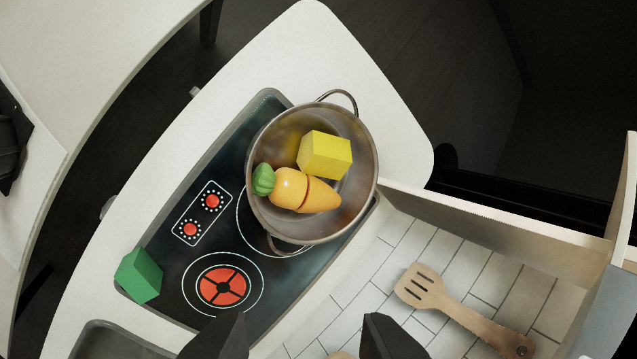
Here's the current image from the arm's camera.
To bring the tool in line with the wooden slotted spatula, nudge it right.
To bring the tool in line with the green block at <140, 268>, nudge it left.
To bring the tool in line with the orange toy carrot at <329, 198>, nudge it right.
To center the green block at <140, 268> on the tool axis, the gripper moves 5.7 inches left and 0.7 inches down.
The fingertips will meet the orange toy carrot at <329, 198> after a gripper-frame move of 0.9 inches right, 1.7 inches up and 5.4 inches forward.
